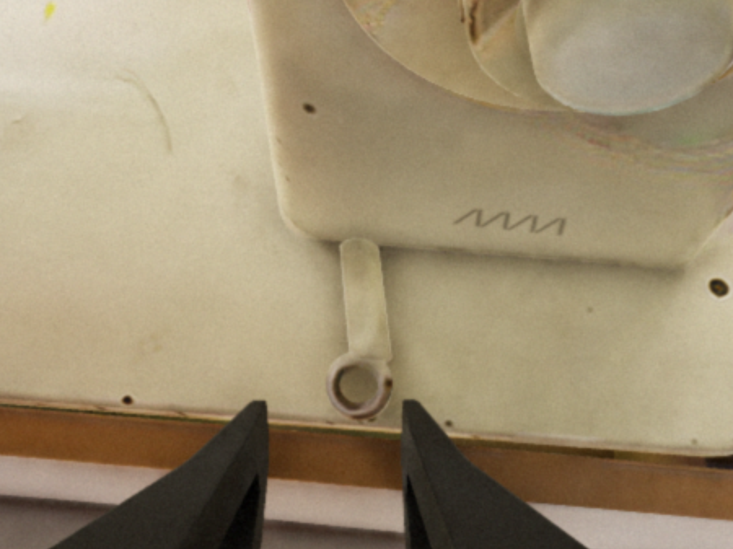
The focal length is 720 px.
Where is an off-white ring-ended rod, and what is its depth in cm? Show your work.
Pixel: (359, 290)
Edge pixels: (359, 237), (359, 419)
Span in the image = 419 − 237 = 182 px
True span ≈ 4.3 cm
Distance from the camera = focal length × true span ÷ span in the image = 720 × 4.3 ÷ 182 = 17.0 cm
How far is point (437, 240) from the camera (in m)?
0.176
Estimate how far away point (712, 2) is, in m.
0.076
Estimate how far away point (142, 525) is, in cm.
9.0
